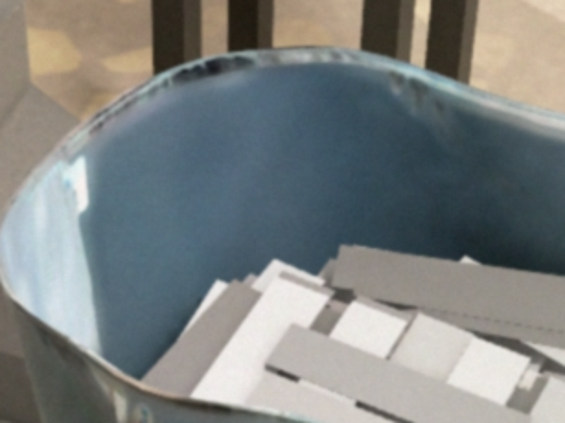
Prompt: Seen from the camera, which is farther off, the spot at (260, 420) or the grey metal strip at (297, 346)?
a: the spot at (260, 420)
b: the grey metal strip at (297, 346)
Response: b

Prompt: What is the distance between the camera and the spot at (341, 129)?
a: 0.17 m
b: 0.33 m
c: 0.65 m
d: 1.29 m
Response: d

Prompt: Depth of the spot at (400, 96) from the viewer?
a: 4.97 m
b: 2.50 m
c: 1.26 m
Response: c

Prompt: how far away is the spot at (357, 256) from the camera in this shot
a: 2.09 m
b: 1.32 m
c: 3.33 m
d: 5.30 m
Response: b

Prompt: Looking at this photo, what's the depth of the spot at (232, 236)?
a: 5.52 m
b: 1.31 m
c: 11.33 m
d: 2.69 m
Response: b

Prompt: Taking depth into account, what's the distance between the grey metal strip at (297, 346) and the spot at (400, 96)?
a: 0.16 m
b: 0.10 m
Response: a

